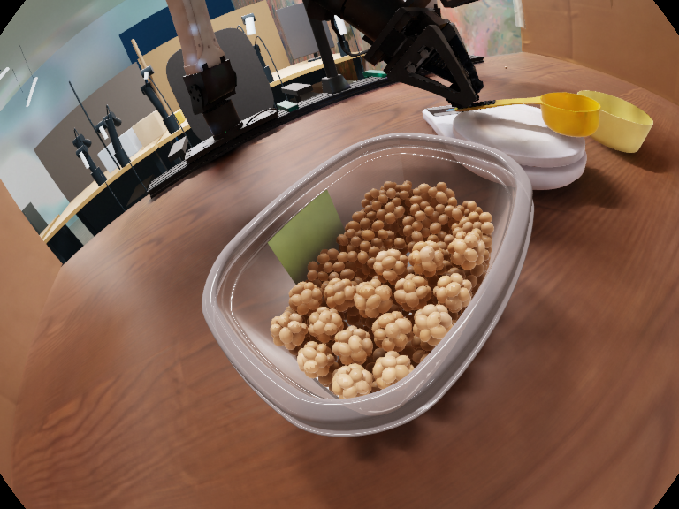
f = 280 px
relative depth the spot at pixel (x=215, y=80) wrt the yellow measuring scoop at (x=585, y=120)	224 millimeters.
the spot at pixel (x=589, y=368) depth (from camera)	101 millimeters.
3D dist the spot at pixel (x=317, y=369) to the yellow measuring scoop at (x=585, y=120)	283 millimeters.
distance camera to the spot at pixel (x=317, y=369)	121 millimeters.
farther target (the spot at pixel (x=552, y=262), the spot at pixel (x=209, y=441))	The spot at pixel (x=552, y=262).
the spot at pixel (x=336, y=273) range from camera	161 millimeters.
the spot at pixel (x=104, y=256) distance from viewpoint	372 millimeters.
